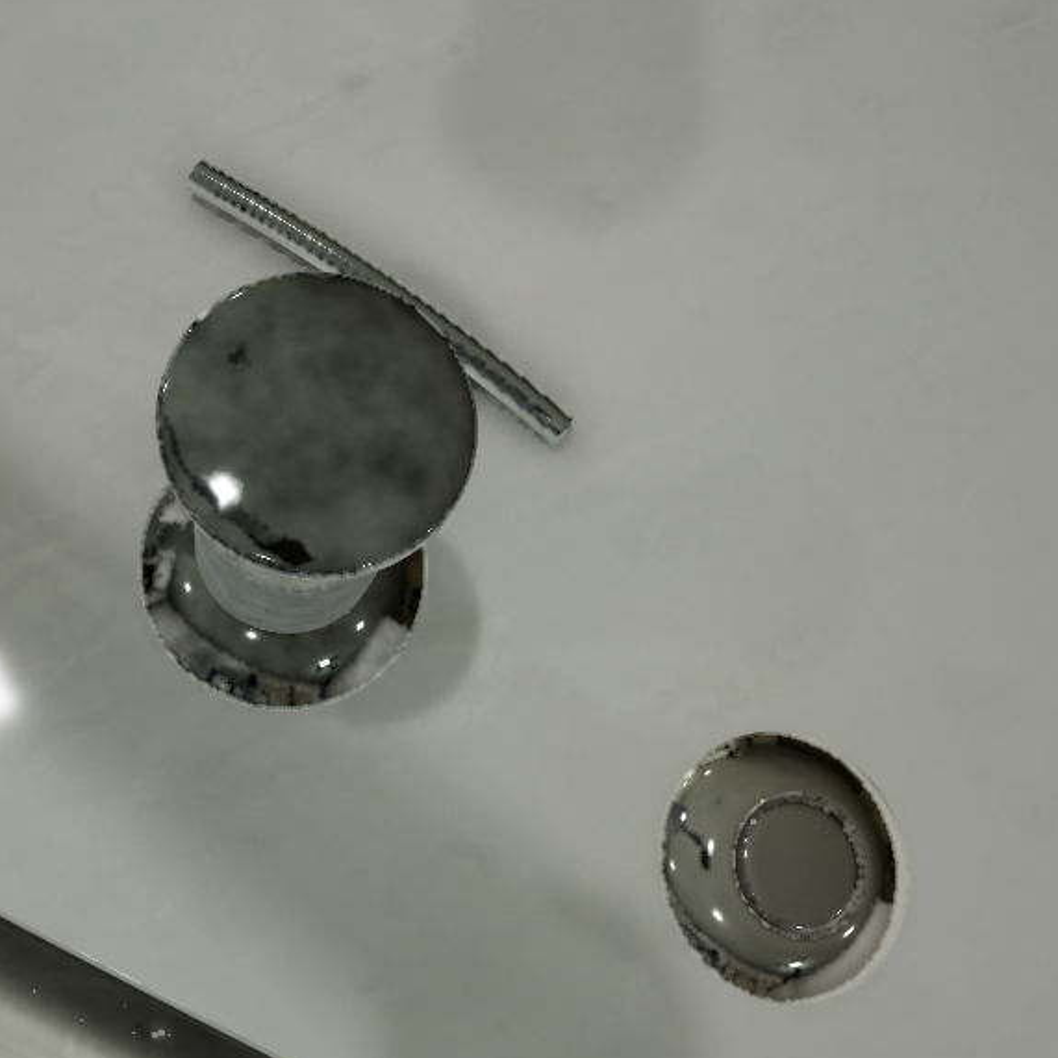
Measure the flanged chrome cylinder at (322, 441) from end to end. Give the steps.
Real size ≈ 3.8 cm
Opposite edges: (264, 278), (372, 580)
Apparent size = sqrt((372 - 264)^2 + (580 - 278)^2) = 321 px
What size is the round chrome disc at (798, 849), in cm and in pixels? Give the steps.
Real size ≈ 2.3 cm
Opposite edges: (798, 799), (798, 933)
Apparent size = 933 - 799 = 134 px
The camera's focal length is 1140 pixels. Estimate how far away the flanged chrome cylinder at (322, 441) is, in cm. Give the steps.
Distance from the camera = focal length * real size / apparent size = 1140 * 3.8 / 321 = 13.5 cm
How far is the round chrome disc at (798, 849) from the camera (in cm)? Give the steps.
Distance from the camera = focal length * real size / apparent size = 1140 * 2.3 / 134 = 19.6 cm
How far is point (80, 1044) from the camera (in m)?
0.40
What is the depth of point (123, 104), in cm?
22.5
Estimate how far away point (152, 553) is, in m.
0.20
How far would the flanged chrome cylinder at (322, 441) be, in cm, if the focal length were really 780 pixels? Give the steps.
Distance from the camera = focal length * real size / apparent size = 780 * 3.8 / 321 = 9.2 cm
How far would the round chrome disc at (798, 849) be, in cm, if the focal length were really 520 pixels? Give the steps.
Distance from the camera = focal length * real size / apparent size = 520 * 2.3 / 134 = 8.9 cm
